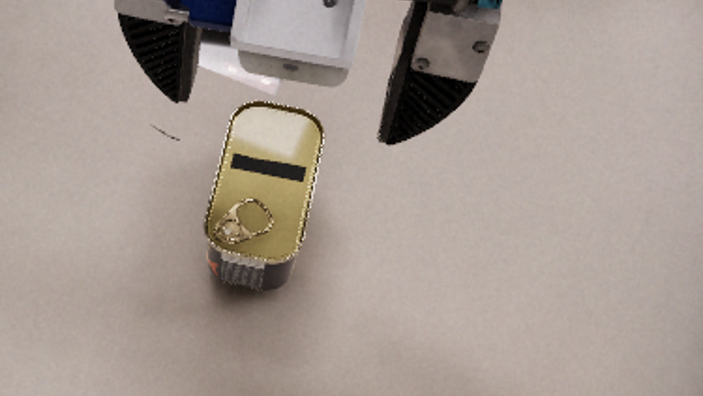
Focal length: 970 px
[request] What depth does the camera see the rectangular food can @ (267, 145) at?
[reply] Around 21.9 inches.
[request] Can you measure the point at (456, 139) to the rectangular food can @ (267, 145)?
[reply] Around 5.4 inches.
[request] Let me check the distance from the point at (222, 380) to the point at (681, 329).
[reply] Around 10.7 inches.
